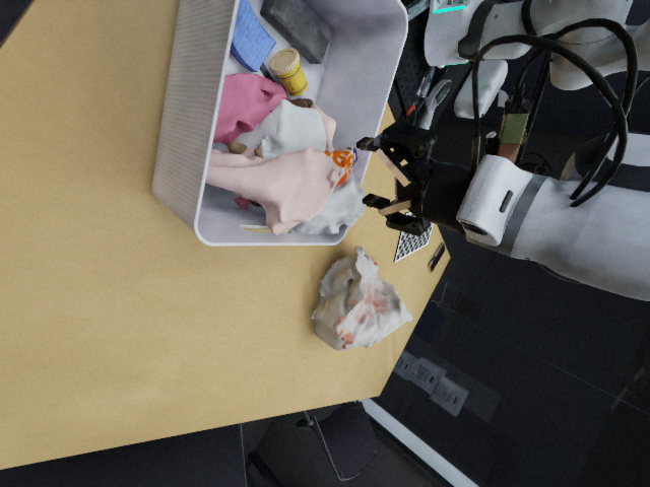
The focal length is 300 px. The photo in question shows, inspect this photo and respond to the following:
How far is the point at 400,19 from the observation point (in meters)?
0.466

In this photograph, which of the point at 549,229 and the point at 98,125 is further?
the point at 98,125

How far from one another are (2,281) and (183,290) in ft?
0.721

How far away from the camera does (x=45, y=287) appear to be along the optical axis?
0.372m

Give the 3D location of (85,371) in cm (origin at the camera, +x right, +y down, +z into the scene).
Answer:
(-35.9, 19.3, 44.5)

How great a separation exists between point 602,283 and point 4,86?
0.587 metres

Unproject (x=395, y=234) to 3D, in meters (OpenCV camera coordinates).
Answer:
(0.260, -0.032, 1.091)

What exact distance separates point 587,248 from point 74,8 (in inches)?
21.35

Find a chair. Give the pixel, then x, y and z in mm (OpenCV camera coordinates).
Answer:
[350,427], at (132, 937, 1507)

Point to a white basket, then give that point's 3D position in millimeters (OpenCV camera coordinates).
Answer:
(216, 207), at (-180, -60, 493)

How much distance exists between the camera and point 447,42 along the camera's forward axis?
2.465 feet

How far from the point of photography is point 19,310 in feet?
1.186

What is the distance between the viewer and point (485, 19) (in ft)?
2.248

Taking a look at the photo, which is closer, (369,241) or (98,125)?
(98,125)

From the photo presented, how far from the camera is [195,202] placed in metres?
0.324

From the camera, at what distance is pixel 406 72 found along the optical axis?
0.831m

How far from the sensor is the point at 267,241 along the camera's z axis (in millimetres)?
412

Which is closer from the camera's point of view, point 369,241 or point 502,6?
point 502,6

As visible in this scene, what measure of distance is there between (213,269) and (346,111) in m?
0.380

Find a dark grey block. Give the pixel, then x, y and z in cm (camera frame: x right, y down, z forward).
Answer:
[305, 36], at (-3.2, -33.7, 48.1)
